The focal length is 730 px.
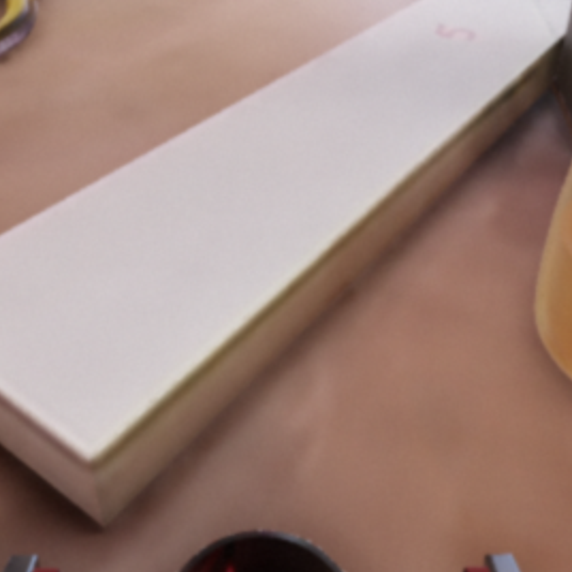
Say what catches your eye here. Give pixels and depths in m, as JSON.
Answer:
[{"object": "long white board", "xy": [188, 278], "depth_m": 0.159}]

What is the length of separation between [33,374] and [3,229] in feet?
0.28

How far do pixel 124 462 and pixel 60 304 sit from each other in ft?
0.12

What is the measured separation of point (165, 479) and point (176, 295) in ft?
0.12

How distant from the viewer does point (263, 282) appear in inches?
6.23

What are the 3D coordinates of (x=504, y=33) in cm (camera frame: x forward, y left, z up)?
(27.6, -8.6, 9.9)

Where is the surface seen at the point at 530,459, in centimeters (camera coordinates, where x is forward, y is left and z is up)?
(15.0, -4.8, -3.4)

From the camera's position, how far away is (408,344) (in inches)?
6.87

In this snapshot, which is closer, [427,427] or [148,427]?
[148,427]

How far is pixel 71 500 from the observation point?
14.0cm

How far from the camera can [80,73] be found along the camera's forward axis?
296 mm

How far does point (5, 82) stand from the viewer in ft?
0.95

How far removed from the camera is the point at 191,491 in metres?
0.14

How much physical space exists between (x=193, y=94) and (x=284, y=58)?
0.05 meters

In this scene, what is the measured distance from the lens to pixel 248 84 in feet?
0.95

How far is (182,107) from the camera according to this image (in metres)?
0.27

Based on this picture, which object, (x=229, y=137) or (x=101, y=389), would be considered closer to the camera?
(x=101, y=389)

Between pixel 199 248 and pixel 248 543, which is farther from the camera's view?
pixel 199 248
